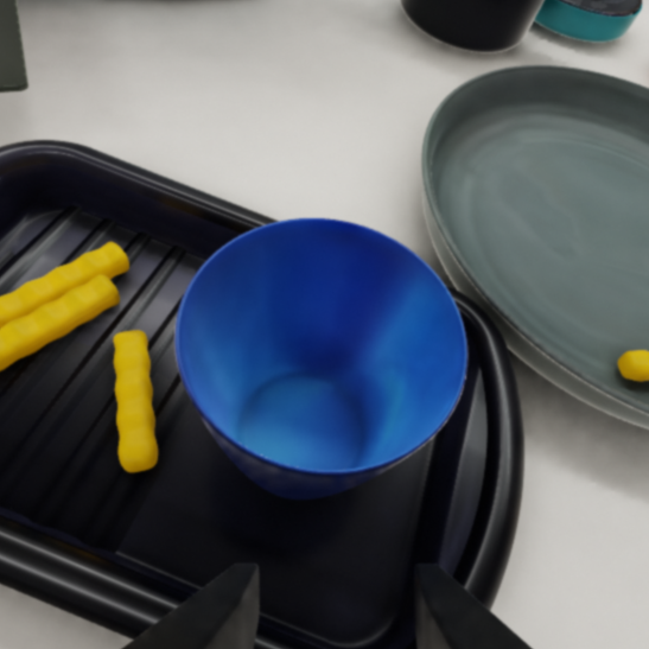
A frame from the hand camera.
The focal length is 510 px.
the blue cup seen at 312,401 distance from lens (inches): 8.3
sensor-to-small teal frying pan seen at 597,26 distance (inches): 15.5
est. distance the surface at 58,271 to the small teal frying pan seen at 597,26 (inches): 17.5
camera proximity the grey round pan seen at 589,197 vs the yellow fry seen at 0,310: yellow fry
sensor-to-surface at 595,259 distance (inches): 10.7
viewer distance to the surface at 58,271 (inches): 8.2
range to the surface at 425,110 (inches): 13.0
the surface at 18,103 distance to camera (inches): 10.9
